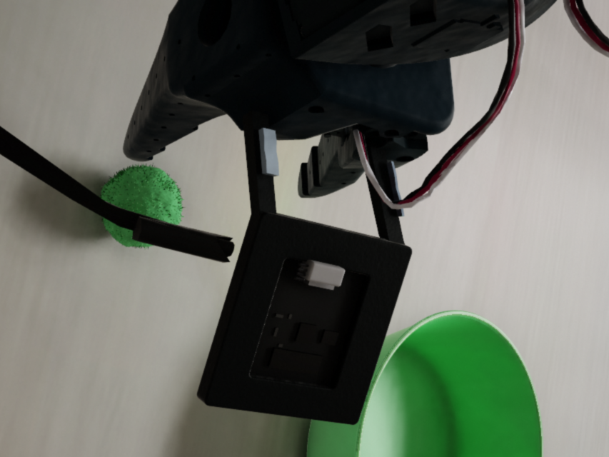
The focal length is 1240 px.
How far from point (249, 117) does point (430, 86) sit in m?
0.050

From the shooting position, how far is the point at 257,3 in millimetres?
292

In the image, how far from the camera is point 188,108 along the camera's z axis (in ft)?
1.082

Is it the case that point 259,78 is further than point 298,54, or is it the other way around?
point 259,78

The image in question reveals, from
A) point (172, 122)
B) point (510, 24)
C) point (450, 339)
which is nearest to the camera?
point (510, 24)

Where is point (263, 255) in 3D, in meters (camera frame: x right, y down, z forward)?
(-0.010, 0.006, 0.297)

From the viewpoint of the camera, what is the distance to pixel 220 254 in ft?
0.945

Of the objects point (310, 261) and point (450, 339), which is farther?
point (450, 339)

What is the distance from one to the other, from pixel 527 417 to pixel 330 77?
268 millimetres

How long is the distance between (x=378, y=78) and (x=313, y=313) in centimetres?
6.1

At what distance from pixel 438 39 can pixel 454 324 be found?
226 mm

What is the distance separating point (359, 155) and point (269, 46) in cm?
4.3

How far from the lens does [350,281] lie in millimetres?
316

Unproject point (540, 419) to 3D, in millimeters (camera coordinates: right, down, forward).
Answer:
(99, 80, 521)

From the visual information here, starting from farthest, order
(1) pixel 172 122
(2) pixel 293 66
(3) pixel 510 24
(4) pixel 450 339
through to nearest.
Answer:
(4) pixel 450 339 > (1) pixel 172 122 > (2) pixel 293 66 > (3) pixel 510 24

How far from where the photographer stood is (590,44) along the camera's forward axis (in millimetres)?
290

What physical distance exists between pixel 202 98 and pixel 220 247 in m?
0.044

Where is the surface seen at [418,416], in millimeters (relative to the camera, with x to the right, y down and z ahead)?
(48, 80, 525)

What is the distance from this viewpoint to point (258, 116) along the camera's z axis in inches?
11.95

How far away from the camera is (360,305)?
317 millimetres

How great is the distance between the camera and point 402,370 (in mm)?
520

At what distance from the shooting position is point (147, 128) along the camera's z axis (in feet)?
1.139

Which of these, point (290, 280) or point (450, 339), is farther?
point (450, 339)
